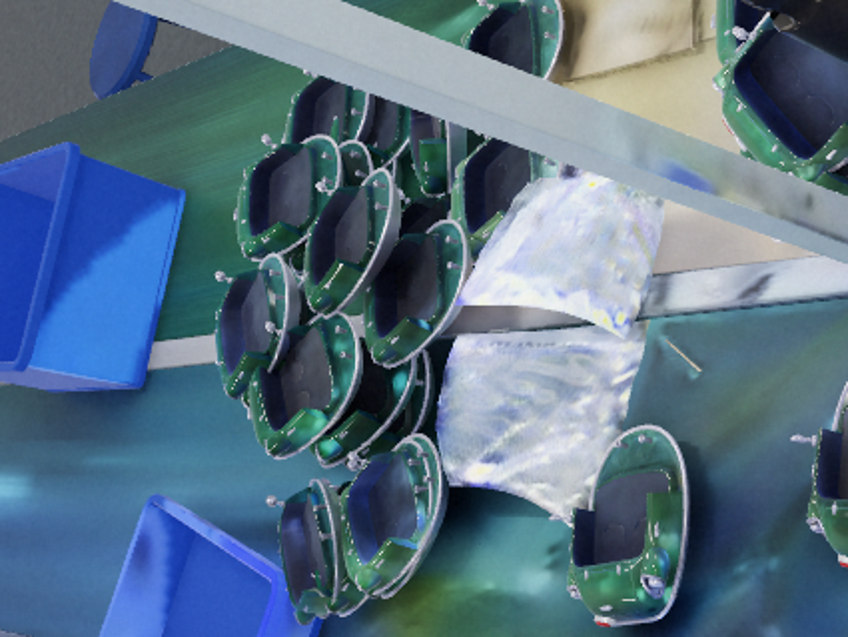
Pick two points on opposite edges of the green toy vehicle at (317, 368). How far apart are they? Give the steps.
Real size ≈ 17.3 cm
Opposite edges: (257, 441), (354, 325)
Size in the image = sqrt((354 - 257)^2 + (441 - 325)^2) = 151 px
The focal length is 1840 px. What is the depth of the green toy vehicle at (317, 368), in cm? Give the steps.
Distance from the camera = focal length * real size / size in the image = 1840 * 17.3 / 151 = 210.8 cm
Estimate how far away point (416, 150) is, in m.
2.144
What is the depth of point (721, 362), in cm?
169.8
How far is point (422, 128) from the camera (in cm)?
217.0
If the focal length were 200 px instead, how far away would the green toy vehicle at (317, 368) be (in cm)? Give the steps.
Distance from the camera = focal length * real size / size in the image = 200 * 17.3 / 151 = 22.9 cm
